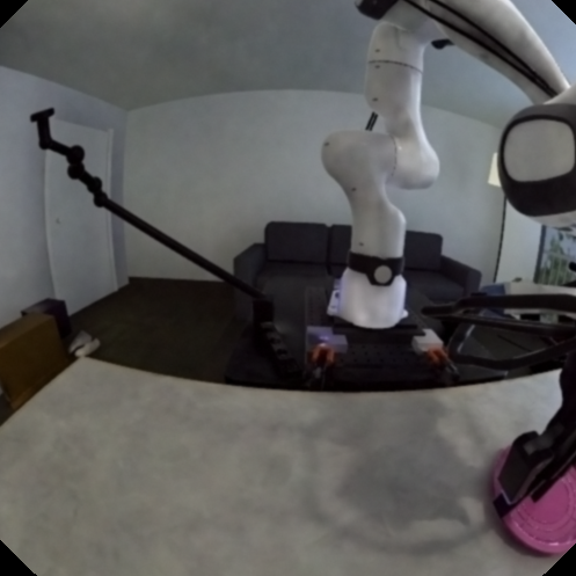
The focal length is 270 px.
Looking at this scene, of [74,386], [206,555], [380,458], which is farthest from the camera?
[74,386]

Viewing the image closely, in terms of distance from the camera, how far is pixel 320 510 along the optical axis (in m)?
0.190

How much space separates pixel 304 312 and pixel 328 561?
0.618 m

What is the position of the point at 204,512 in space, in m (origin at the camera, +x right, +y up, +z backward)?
(-0.079, -0.212, -0.179)

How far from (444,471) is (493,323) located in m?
0.224

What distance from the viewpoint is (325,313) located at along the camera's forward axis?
0.661 meters

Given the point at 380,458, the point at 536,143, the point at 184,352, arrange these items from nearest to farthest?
the point at 536,143 → the point at 380,458 → the point at 184,352

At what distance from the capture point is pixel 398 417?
312 mm

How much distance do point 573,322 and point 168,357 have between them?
1.979m

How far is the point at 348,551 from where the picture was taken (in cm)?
14.5

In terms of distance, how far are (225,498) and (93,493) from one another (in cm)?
14.4

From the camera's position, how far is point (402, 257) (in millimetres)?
493

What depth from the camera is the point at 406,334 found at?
499mm

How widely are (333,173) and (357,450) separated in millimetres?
445

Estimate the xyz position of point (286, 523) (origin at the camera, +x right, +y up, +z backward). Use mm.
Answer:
(-1, -215, -177)

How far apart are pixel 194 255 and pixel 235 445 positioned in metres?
0.404

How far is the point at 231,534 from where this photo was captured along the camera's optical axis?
0.525 feet

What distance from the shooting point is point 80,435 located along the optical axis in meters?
0.231

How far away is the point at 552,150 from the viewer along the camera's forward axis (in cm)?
8.9

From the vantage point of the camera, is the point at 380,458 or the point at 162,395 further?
the point at 162,395

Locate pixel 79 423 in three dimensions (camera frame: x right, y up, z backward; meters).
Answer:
(-0.281, -0.184, -0.248)

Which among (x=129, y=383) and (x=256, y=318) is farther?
(x=256, y=318)

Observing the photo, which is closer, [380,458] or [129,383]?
[380,458]
